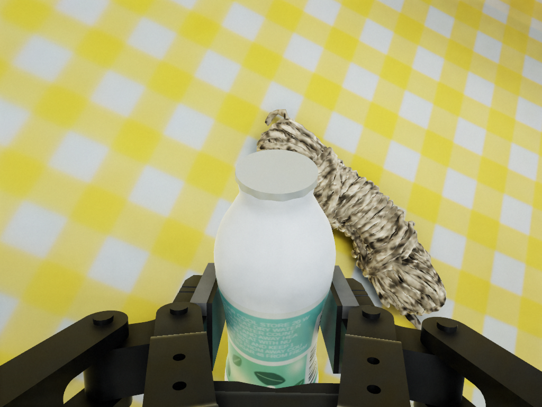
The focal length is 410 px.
> What's the z-distance of the rope coil at 381,250 from the camera? Answer in centimeters. Roughly is fine.
27 cm
> Relative to the camera, is the surface at 496,136 nearer than the surface at 192,248? (yes/no)
no
> How far off is the surface at 313,142 from whoever took this picture? Answer in centimeters. Roughly is fine.
27 cm
> Give me the depth of the surface at 195,155. Answer in centimeters. Roughly is fine.
29 cm
> How far into the scene is the surface at 160,298, counting from the camera? Answer in centimeters. Roughly is fine.
26 cm
> Please tell me the depth of the surface at 210,379 as seen from the camera. Answer in centimeters. Roughly is fine.
7 cm
